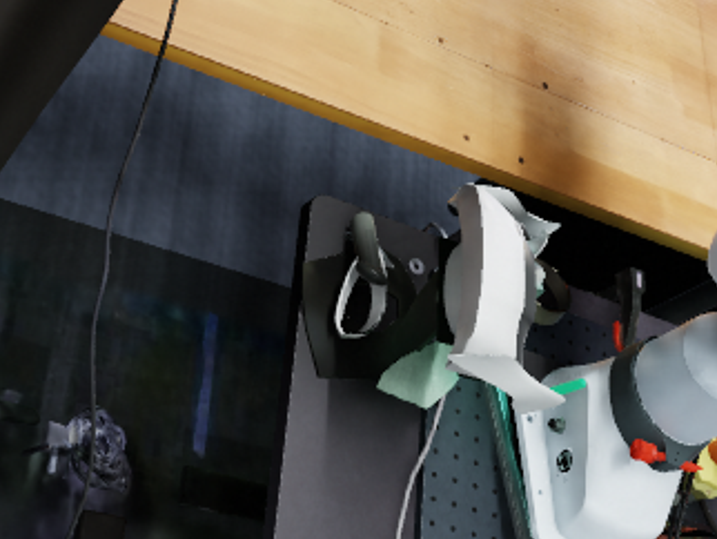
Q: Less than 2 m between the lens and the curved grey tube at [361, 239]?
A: Yes
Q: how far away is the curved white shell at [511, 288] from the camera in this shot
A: 1.17 m
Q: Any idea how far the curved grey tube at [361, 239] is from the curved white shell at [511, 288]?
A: 0.23 m
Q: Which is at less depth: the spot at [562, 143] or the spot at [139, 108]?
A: The spot at [562, 143]
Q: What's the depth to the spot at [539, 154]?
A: 1.57 m
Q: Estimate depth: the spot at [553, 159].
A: 1.58 m
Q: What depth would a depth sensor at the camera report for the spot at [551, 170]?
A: 1.57 m
